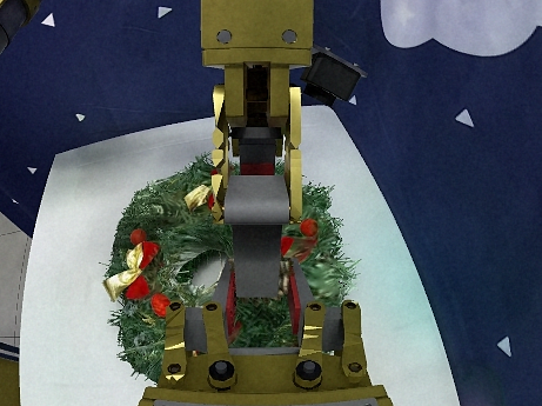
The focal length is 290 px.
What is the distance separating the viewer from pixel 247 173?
0.191 metres

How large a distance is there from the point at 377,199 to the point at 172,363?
42.8 cm

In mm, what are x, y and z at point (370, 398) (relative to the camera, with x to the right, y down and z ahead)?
(37, 69, 84)

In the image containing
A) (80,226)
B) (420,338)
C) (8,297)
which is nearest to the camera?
(420,338)

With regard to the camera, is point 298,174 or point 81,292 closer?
point 298,174

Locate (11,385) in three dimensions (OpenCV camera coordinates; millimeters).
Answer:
(-442, 299, 284)

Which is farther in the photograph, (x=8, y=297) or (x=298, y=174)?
(x=8, y=297)

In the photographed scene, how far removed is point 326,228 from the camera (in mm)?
357

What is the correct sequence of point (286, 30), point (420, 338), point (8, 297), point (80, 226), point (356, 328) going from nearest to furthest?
point (286, 30) < point (356, 328) < point (420, 338) < point (80, 226) < point (8, 297)

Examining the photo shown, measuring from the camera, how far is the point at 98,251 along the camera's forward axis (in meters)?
0.392

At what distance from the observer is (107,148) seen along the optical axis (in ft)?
1.696

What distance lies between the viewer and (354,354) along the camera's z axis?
11.2 centimetres

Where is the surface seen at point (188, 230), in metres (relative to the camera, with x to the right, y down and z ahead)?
(-0.103, 0.033, 0.357)

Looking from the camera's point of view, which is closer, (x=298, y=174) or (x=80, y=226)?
(x=298, y=174)

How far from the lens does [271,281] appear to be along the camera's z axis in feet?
0.497

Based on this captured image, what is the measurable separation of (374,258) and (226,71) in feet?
1.211

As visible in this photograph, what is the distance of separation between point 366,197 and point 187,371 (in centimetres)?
41.8

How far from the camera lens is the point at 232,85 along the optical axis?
10.2 cm

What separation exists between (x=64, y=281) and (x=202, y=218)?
0.808 feet

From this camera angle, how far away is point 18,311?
0.960 meters

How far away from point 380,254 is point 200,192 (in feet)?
0.885

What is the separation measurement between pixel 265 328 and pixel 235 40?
11.09 inches

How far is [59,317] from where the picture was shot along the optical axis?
1.072 feet
